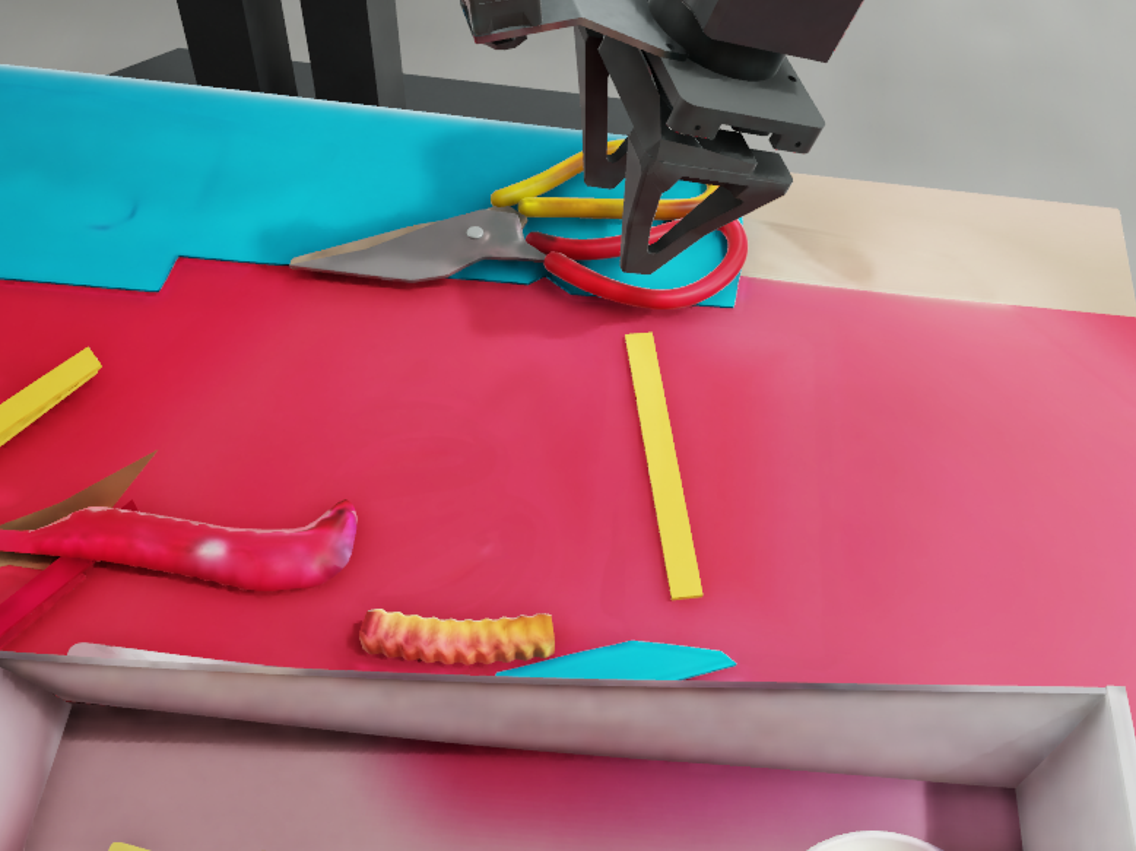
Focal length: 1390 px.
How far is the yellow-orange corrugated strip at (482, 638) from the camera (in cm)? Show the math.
Actual size ≈ 7.2 cm
Opposite edges: (359, 635), (554, 640)
Size in the image = √((554 - 359)² + (640 - 635)²) = 195 px
Distance = focal length · actual size / size in the image = 1390 · 7.2 / 195 = 51.3 cm
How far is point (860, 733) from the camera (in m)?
0.472
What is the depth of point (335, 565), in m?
0.541
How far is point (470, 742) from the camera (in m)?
0.499
